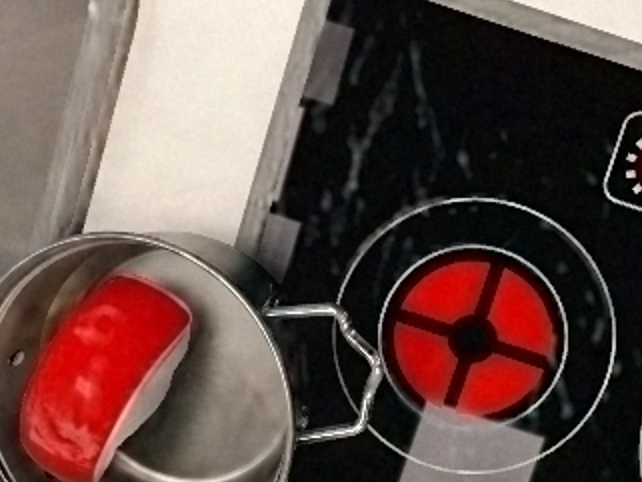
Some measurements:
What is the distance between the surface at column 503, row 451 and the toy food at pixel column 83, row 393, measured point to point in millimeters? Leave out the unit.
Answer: 125
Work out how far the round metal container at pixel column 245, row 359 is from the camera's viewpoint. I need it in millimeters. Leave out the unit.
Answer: 200
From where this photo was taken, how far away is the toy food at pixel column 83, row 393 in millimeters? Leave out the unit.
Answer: 181
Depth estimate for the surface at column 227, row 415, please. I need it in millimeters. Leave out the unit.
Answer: 206
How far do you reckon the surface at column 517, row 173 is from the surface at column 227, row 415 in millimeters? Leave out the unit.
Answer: 121
